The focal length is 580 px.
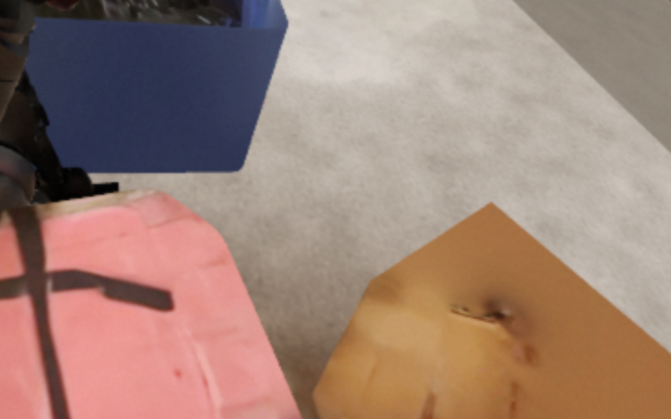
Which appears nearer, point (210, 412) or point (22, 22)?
point (210, 412)

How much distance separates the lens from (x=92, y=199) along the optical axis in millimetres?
415

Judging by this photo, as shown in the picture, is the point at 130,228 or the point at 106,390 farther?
the point at 130,228

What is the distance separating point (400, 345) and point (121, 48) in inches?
25.67

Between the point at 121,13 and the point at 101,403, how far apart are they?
2.969 feet

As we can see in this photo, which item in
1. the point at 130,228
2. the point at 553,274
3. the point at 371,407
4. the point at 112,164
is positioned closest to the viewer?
the point at 130,228

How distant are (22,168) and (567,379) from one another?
725 millimetres

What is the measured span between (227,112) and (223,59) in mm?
132

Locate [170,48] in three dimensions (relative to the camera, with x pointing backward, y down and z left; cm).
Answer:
(-95.5, -27.7, 28.4)

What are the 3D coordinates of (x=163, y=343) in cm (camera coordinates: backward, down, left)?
(-34.4, 8.0, 10.4)

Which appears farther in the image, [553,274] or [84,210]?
[553,274]

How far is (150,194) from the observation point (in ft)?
1.40

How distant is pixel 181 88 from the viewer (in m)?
1.03

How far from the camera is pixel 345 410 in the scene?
0.68m

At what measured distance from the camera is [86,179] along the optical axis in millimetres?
1081

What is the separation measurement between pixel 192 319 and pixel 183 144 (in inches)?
33.46

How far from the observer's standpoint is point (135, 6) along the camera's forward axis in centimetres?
105.3

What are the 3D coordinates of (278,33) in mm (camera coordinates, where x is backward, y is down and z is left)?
(-983, -307, 102)

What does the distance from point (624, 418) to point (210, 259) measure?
1.999 ft

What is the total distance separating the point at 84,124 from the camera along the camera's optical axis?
1054 mm

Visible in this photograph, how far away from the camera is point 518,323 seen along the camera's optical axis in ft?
2.68

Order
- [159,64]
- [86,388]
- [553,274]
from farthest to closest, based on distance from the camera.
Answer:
[159,64] > [553,274] > [86,388]

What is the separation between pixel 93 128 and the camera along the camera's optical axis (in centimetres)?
106.6
